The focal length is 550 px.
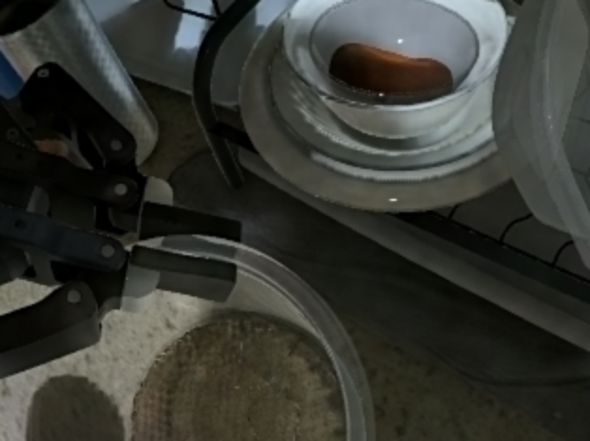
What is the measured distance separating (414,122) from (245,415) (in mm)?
193

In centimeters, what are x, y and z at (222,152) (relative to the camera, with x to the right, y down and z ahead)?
(-5.6, -5.1, 41.4)

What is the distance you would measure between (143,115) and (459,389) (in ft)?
1.140

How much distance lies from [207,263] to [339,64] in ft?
0.712

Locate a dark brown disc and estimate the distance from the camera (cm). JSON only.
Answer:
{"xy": [201, 398], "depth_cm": 24.0}

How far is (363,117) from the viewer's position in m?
0.318

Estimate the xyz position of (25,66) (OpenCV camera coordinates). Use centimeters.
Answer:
(-20.3, -10.8, 36.2)

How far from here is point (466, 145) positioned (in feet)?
1.033

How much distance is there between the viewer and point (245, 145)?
14.81 inches

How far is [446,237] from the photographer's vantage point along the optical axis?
314 mm

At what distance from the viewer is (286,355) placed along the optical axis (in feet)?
0.782

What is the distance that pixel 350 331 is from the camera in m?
0.386

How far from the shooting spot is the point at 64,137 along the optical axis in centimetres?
21.3

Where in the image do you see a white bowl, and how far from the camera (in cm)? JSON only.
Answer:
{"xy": [493, 40], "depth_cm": 31.4}

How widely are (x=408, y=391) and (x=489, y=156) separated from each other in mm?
168

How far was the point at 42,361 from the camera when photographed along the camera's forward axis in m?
0.170
